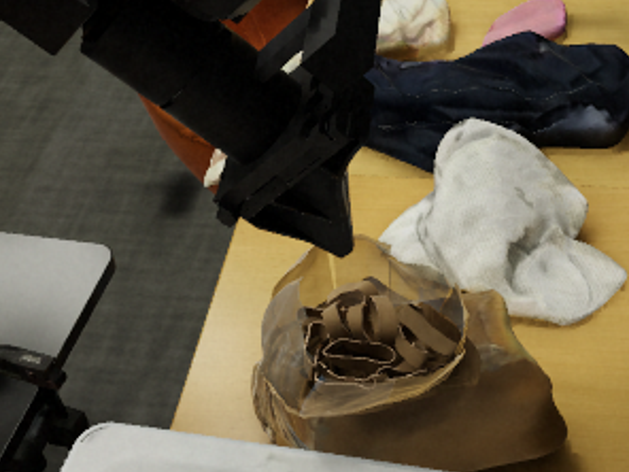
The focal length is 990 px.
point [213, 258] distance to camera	81 in
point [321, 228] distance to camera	24 in
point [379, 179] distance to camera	41 in
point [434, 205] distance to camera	38 in
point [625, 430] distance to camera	31 in
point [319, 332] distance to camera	29 in
